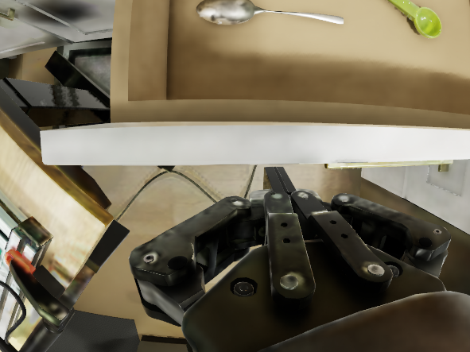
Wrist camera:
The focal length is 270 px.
How far must I translate sideways so my jaws align with the steel spoon located at <232, 9> in mm?
Answer: left: 19mm
How far must I translate sideways so my jaws align with the green spoon located at <433, 24>?
1) right: 234mm
2) left: 234mm
Answer: 1) right: 234mm
Give the up/down error between the gripper's forward axis and the green spoon located at <433, 24>, measured in the wrist camera view.
1) down: 144mm
2) up: 144mm
Answer: 2) up: 144mm
